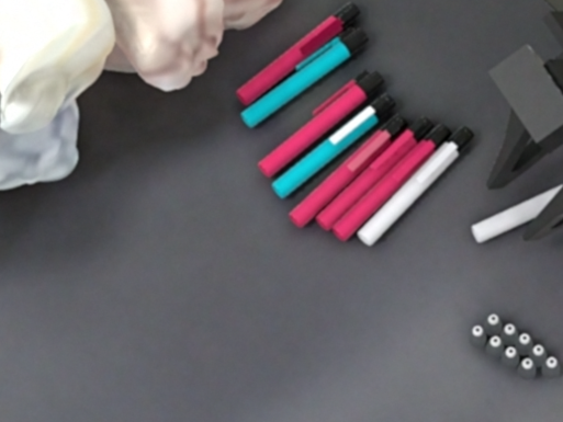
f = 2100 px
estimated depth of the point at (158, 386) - 109 cm
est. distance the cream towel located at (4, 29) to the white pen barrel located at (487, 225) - 27 cm
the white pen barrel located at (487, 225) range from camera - 110 cm
